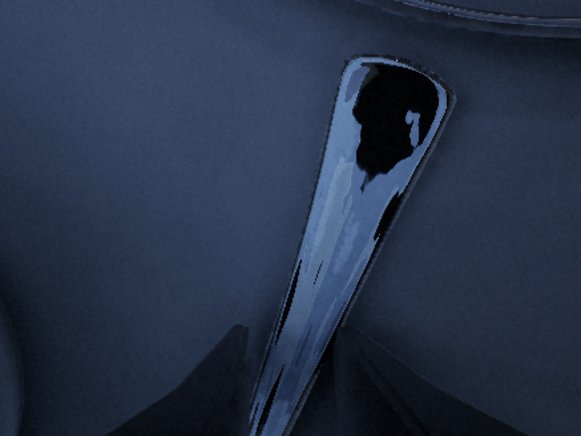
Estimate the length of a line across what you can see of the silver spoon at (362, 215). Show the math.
True size ≈ 5.5 cm
Edge pixels: (320, 371), (405, 58)
Apparent size = √((405 - 320)² + (371 - 58)²) = 324 px
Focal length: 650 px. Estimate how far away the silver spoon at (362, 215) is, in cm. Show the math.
Distance from the camera = focal length · true size / apparent size = 650 · 5.5 / 324 = 11.0 cm
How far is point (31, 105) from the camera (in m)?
0.126
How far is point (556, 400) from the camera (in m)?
0.107
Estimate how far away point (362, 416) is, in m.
0.085
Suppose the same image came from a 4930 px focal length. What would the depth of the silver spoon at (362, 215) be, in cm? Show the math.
Distance from the camera = focal length · true size / apparent size = 4930 · 5.5 / 324 = 83.7 cm
